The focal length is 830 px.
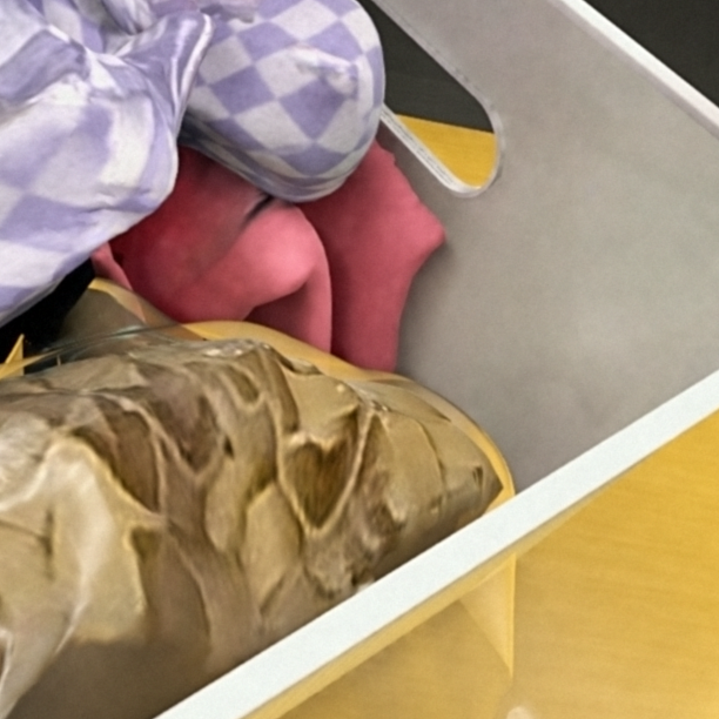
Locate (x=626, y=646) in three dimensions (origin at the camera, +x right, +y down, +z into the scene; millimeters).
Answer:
(90, 98, 296)

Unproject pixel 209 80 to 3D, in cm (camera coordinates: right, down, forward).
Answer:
(-3.9, -7.3, 21.2)

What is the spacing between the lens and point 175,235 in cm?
24.9

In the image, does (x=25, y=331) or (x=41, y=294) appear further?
(x=25, y=331)

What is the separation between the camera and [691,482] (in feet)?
1.116

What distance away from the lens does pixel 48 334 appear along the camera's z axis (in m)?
0.198

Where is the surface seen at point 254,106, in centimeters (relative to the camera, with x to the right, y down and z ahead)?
(-2.7, -6.5, 20.8)

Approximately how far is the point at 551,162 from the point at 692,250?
45 millimetres

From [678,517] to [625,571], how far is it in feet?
0.114

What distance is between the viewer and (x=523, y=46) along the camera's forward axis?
223mm

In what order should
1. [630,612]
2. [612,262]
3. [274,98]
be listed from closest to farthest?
[274,98] → [612,262] → [630,612]

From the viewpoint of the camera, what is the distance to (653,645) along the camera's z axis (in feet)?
0.979

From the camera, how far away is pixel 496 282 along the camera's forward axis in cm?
26.5

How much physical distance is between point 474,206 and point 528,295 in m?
0.032

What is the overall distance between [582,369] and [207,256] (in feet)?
0.378

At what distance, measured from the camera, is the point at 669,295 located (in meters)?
0.218

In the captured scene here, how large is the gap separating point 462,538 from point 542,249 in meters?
0.142

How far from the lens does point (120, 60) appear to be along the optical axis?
0.161 m

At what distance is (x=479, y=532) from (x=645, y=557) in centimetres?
21.8

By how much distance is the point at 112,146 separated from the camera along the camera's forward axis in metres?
0.150

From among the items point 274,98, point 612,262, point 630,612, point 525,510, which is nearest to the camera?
point 525,510

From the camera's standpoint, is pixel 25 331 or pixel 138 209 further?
pixel 25 331
